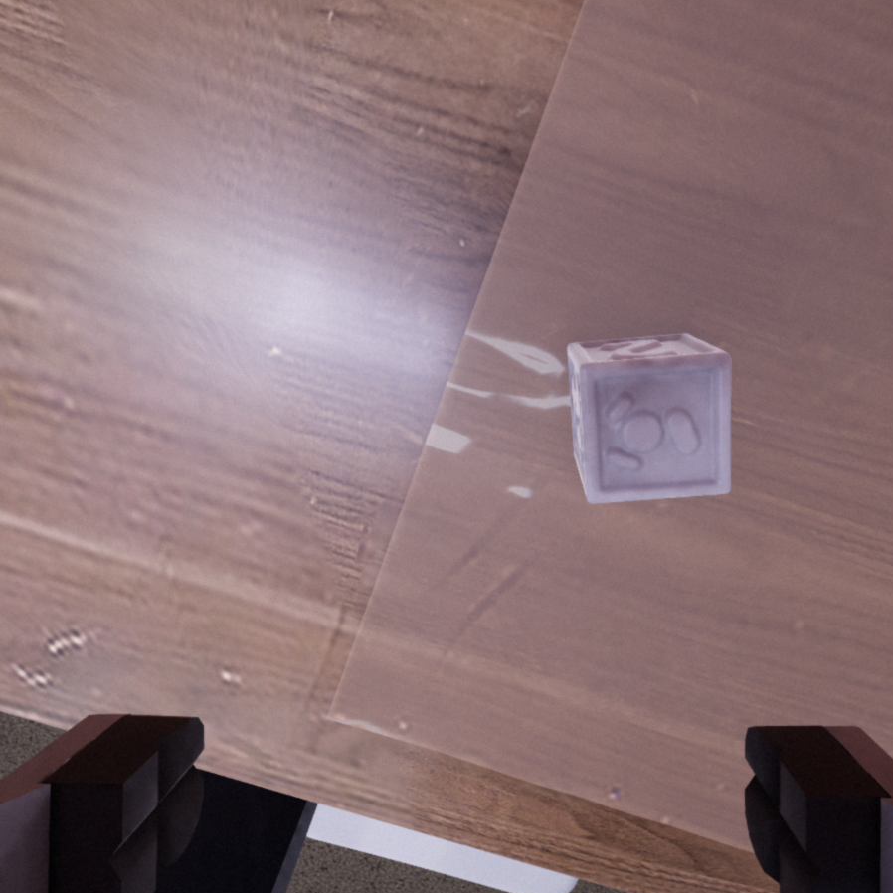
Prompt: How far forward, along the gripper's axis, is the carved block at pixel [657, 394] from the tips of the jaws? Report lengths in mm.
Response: 118 mm

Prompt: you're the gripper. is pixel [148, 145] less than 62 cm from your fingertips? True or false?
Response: True

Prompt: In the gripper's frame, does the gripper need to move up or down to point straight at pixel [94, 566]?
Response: Down

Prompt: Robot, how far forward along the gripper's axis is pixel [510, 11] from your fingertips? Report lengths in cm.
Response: 13.6 cm

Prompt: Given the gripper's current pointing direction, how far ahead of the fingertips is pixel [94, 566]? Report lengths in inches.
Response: 7.6 in

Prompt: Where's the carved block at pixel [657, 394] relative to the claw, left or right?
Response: Right

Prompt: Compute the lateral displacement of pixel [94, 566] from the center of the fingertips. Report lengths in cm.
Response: 19.8 cm left

